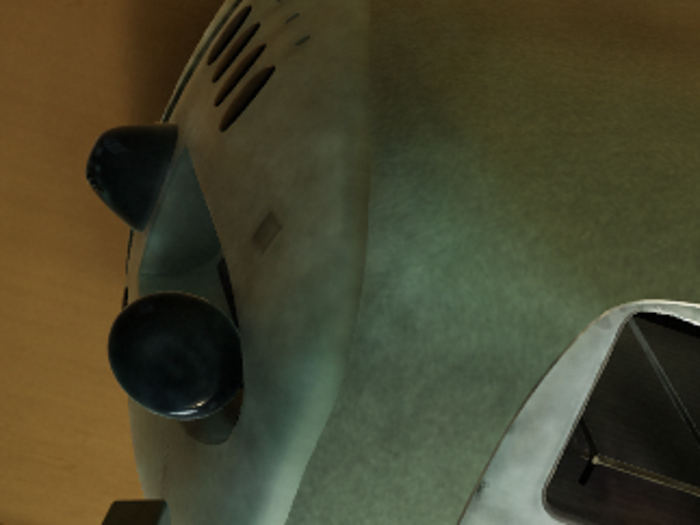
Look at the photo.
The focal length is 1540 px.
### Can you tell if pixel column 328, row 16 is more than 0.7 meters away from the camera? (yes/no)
No

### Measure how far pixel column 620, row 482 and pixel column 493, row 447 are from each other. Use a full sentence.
The segment joining pixel column 620, row 482 and pixel column 493, row 447 has a length of 0.050 meters.

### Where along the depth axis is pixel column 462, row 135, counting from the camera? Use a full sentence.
Relative to the camera, pixel column 462, row 135 sits at a depth of 0.254 meters.

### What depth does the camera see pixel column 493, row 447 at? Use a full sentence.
The scene depth at pixel column 493, row 447 is 0.237 meters.

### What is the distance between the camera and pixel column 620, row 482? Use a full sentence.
Pixel column 620, row 482 lies at roughly 0.278 meters from the camera.

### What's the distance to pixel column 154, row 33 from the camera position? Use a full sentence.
Pixel column 154, row 33 appears at a camera distance of 0.397 meters.

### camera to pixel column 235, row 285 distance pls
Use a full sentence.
The scene depth at pixel column 235, row 285 is 0.264 meters.

